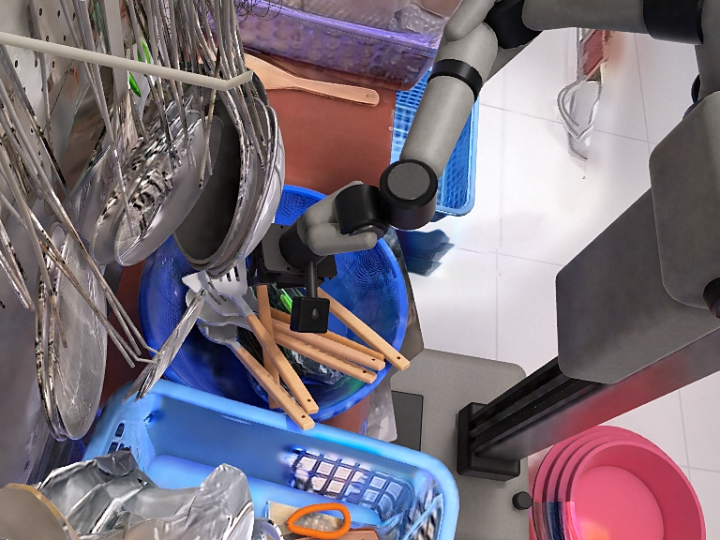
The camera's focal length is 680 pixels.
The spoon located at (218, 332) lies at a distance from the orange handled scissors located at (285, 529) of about eleven inches.
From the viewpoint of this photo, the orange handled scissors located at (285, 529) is thirty-four inches away.
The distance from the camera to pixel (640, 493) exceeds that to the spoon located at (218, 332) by thirty-one inches.
